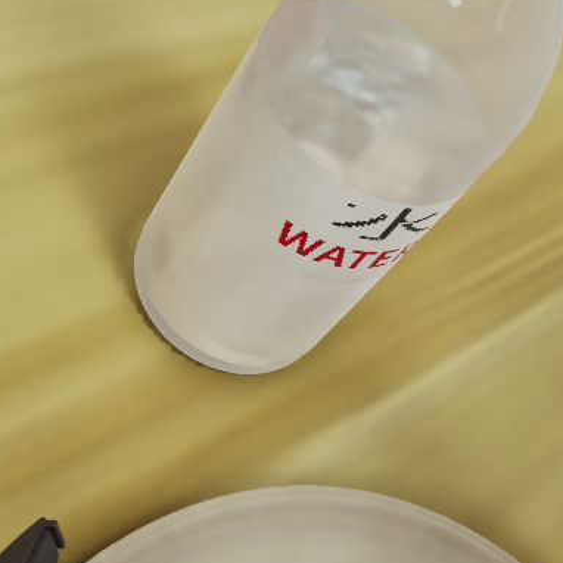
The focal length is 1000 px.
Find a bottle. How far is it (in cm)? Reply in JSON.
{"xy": [327, 145], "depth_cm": 20.6}
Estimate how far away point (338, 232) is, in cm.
22.3
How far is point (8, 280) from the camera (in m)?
0.262
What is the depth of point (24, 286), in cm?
26.4
